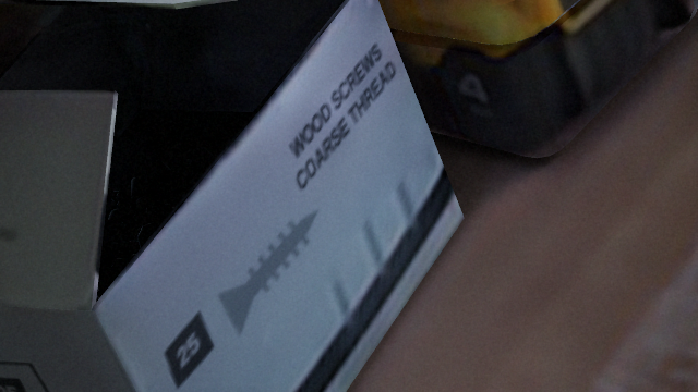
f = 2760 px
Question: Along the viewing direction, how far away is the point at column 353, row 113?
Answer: 67.7 centimeters

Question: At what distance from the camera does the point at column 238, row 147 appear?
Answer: 63.9 centimeters

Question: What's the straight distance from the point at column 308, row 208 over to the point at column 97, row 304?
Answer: 7.9 centimeters

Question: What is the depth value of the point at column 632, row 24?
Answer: 73.7 centimeters

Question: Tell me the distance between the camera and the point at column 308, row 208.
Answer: 66.3 centimeters

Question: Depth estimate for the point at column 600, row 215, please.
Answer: 70.6 centimeters

